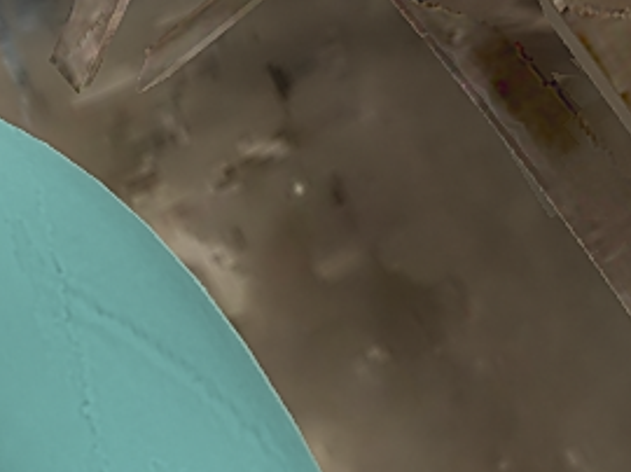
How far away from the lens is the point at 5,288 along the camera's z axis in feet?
0.862

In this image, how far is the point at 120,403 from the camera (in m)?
0.261

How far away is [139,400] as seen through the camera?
26.1cm

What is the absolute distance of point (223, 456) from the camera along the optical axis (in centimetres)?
26.3

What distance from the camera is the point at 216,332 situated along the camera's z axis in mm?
275

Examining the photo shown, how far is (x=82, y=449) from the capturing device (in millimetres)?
258

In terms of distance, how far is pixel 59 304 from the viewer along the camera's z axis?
0.865ft

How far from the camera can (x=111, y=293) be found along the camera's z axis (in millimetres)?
268

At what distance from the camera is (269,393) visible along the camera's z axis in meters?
0.276
